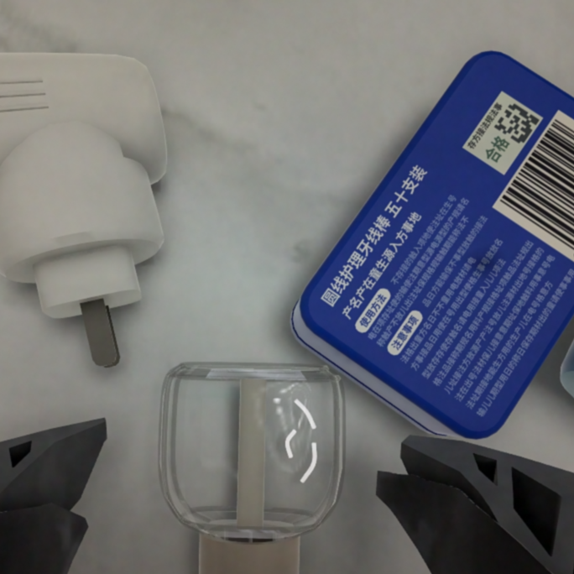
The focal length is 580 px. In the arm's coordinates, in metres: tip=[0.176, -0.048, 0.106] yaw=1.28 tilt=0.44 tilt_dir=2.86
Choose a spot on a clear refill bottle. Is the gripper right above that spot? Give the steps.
Clear refill bottle: pixel (253, 424)
Where the gripper would land: (248, 457)
Gap right in the picture ≈ 0.001 m
Gap up in the picture ≈ 0.008 m
Picture right, in the arm's axes = (cos(yaw), sin(yaw)) = (cos(1.28), sin(1.28)) = (0.287, 0.958)
Picture up, in the arm's axes = (-sin(yaw), cos(yaw)) = (-0.958, 0.287)
Move = gap right × picture right + gap up × picture up = 0.001 × (0.287, 0.958) + 0.008 × (-0.958, 0.287) = (-0.007, 0.003) m
Goal = tip + move = (0.176, -0.048) + (-0.007, 0.003) = (0.169, -0.045) m
Length of the move = √((-0.007)² + 0.003²) = 0.008 m
Lined up (within 0.02 m)? 0.008 < 0.02, so yes
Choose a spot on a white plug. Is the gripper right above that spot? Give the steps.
White plug: pixel (58, 219)
Where the gripper would land: (248, 457)
Gap right in the picture ≈ -0.043 m
Gap up in the picture ≈ 0.052 m
Picture right, in the arm's axes = (cos(yaw), sin(yaw)) = (cos(1.28), sin(1.28)) = (0.287, 0.958)
Picture up, in the arm's axes = (-sin(yaw), cos(yaw)) = (-0.958, 0.287)
Move = gap right × picture right + gap up × picture up = -0.043 × (0.287, 0.958) + 0.052 × (-0.958, 0.287) = (-0.062, -0.026) m
Goal = tip + move = (0.176, -0.048) + (-0.062, -0.026) = (0.114, -0.074) m
Length of the move = √((-0.062)² + (-0.026)²) = 0.067 m
Lined up (within 0.02 m)? 0.067 ≥ 0.02, so no
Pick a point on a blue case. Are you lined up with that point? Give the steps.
Blue case: pixel (488, 180)
Where the gripper would land: (248, 457)
Gap right in the picture ≈ 0.056 m
Gap up in the picture ≈ 0.067 m
Picture right, in the arm's axes = (cos(yaw), sin(yaw)) = (cos(1.28), sin(1.28)) = (0.287, 0.958)
Picture up, in the arm's axes = (-sin(yaw), cos(yaw)) = (-0.958, 0.287)
Move = gap right × picture right + gap up × picture up = 0.056 × (0.287, 0.958) + 0.067 × (-0.958, 0.287) = (-0.048, 0.073) m
Goal = tip + move = (0.176, -0.048) + (-0.048, 0.073) = (0.128, 0.025) m
Length of the move = √((-0.048)² + 0.073²) = 0.087 m
Lined up (within 0.02 m)? 0.087 ≥ 0.02, so no
